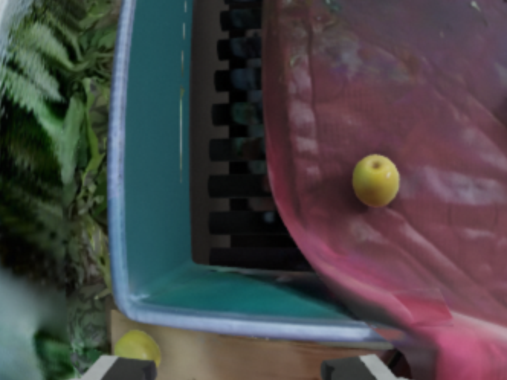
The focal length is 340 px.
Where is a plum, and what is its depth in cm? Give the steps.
Position in the image: (379, 190)
Edge pixels: (375, 154), (375, 207)
Apparent size = 207 - 154 = 53 px
True size: about 3.0 cm
Depth = focal length * true size / apparent size = 340 * 3.0 / 53 = 19.2 cm
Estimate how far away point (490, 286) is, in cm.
18.9
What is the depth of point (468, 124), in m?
0.196
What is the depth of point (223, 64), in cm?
47.8
